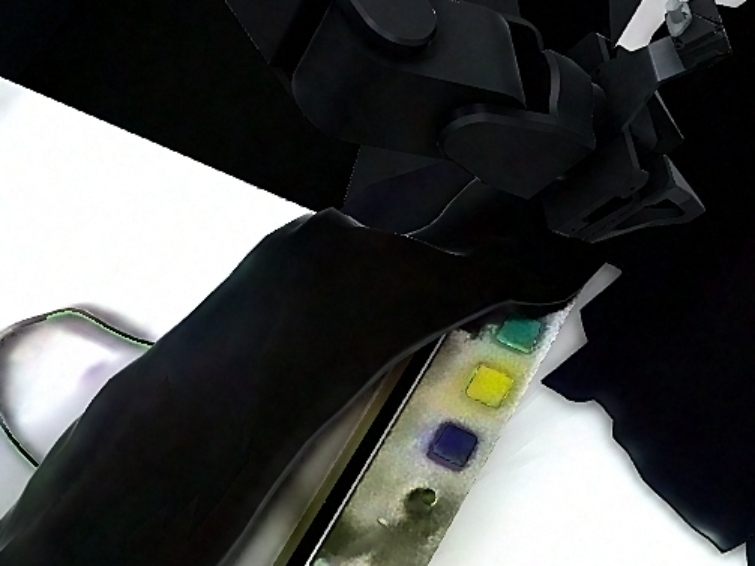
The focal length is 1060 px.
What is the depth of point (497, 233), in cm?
76.0
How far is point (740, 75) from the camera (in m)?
0.801
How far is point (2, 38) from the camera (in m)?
2.189
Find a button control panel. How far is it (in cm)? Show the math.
Position in the image: (353, 544)
Edge pixels: (404, 405), (489, 453)
Span in the image = sqrt((489 - 404)**2 + (453 - 405)**2) = 98 px
Actual span ~ 7.1 cm
Depth = focal length * actual span / span in the image = 1060 * 7.1 / 98 = 76.8 cm
